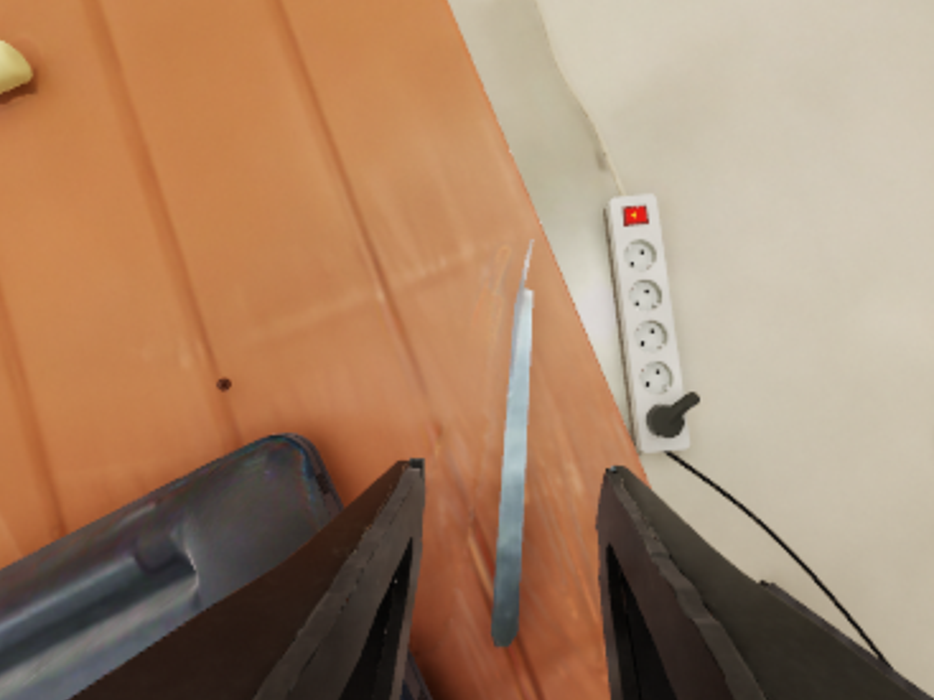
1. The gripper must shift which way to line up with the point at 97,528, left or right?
Left
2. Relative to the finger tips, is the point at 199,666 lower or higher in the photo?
Lower
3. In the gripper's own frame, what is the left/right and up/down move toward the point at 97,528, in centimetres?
11.0 centimetres left; 3.7 centimetres down
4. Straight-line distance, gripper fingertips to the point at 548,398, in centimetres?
5.8 centimetres
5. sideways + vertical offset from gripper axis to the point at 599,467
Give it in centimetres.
2.7 centimetres right; 3.4 centimetres down
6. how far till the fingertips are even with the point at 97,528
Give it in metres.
0.017 metres
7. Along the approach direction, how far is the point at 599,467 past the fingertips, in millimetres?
43 millimetres
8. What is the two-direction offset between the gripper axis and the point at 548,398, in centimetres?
1.1 centimetres right; 1.7 centimetres down
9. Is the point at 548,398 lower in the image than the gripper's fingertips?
No
